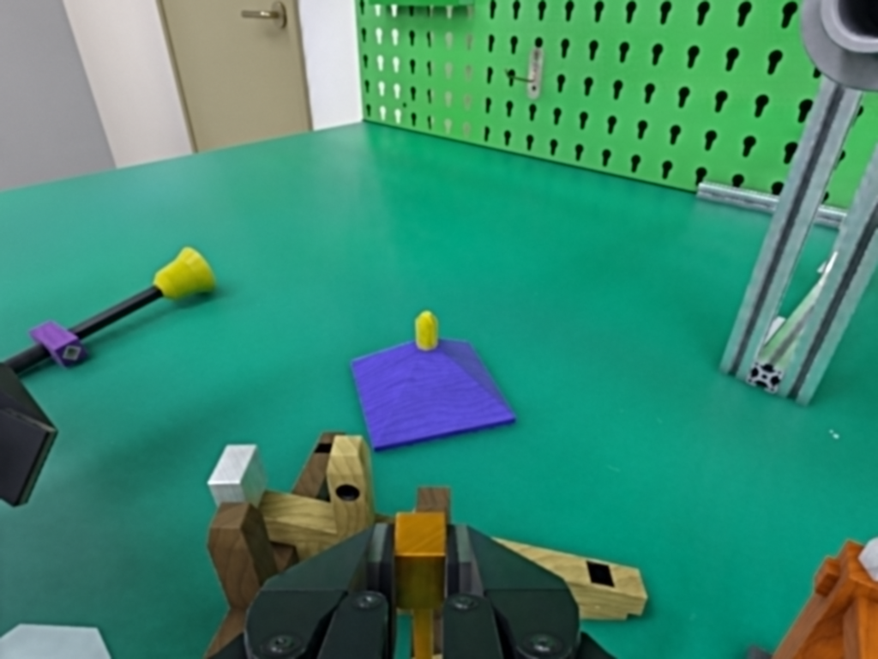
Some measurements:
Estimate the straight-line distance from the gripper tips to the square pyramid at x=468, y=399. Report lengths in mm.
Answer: 219 millimeters.
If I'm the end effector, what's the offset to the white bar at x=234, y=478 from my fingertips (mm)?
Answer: 72 millimeters left / 8 millimeters up / 66 millimeters forward.
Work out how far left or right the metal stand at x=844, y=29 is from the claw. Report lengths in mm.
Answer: 145 millimeters right.
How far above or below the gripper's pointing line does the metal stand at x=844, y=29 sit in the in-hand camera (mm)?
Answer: 167 millimeters up.
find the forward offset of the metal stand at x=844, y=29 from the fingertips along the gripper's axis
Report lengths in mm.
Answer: 48 millimeters.
